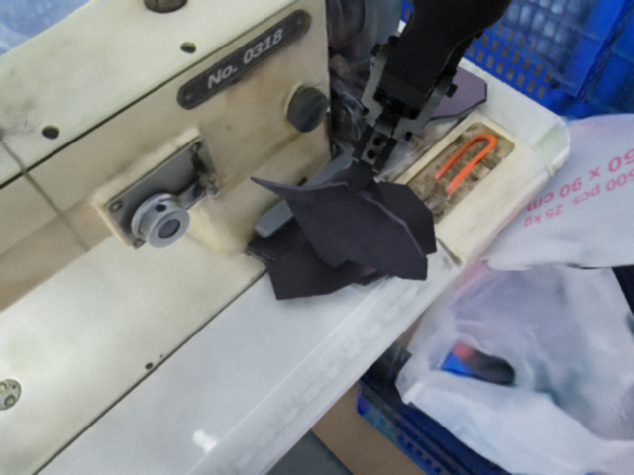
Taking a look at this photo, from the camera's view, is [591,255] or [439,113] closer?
[591,255]

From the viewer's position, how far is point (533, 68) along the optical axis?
1403 millimetres

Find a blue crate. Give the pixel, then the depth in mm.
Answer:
[371, 414], 1130 mm

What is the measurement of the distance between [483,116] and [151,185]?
1.227 ft

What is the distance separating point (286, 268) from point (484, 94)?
285 mm

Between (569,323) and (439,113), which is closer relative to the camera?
(439,113)

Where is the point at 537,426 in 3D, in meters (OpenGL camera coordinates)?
(0.198, -0.170, -0.500)

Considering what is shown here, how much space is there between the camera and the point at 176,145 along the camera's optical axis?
1.213 feet

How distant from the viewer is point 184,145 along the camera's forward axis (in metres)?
0.37

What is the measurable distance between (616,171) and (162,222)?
0.46 metres

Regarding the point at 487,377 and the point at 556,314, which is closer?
the point at 487,377

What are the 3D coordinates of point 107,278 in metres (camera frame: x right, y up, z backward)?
(-0.194, -0.038, -0.515)

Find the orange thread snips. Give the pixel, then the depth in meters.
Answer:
[450,188], 0.538 meters

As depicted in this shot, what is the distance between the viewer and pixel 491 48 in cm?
148.1

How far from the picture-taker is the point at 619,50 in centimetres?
119.8

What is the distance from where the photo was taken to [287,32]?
380 mm

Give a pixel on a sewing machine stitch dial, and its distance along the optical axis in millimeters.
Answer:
(166, 222), 373 millimeters

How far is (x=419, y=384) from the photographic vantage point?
1.842ft

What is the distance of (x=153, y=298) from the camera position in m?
0.50

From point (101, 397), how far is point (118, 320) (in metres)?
0.07
